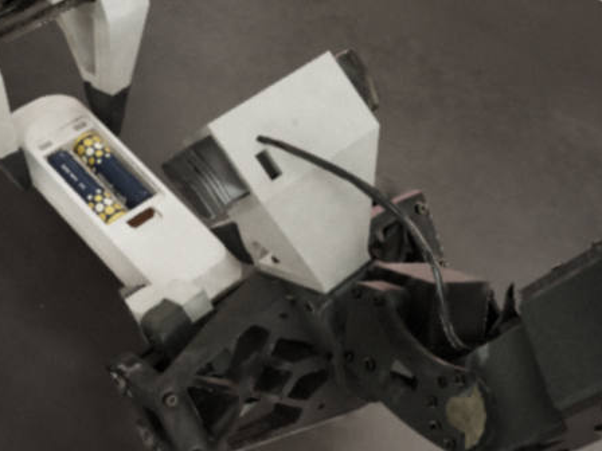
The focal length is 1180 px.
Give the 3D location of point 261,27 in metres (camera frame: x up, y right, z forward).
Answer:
(0.123, -0.025, 0.734)

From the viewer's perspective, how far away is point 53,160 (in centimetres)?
58.5

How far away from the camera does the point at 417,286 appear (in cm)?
41.8

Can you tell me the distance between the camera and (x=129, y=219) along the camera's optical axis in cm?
57.1

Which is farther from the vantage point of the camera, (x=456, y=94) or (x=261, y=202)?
(x=456, y=94)

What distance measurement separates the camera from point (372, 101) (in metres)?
0.427

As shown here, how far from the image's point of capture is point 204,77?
0.704 m

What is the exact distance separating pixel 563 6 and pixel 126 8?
34.0cm

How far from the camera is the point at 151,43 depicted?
0.715 metres

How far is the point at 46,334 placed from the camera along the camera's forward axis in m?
0.592

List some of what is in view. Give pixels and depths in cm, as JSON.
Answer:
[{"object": "battery", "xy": [122, 191], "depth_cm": 58.1}]

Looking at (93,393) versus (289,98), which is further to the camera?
(93,393)

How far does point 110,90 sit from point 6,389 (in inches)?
6.10

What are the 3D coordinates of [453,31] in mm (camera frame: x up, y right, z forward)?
(125, 98, 752)

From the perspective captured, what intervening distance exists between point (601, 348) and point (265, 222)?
0.135 meters

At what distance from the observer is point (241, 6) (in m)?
0.743

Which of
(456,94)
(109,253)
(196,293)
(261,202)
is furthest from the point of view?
(456,94)

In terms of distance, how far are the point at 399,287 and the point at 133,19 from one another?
0.221 metres
